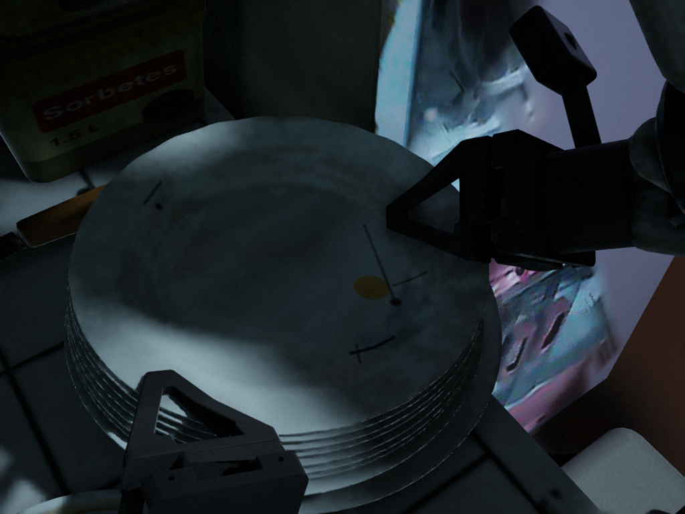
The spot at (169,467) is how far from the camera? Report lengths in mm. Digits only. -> 305
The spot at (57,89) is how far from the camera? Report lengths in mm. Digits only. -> 529
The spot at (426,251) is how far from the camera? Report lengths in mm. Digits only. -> 446
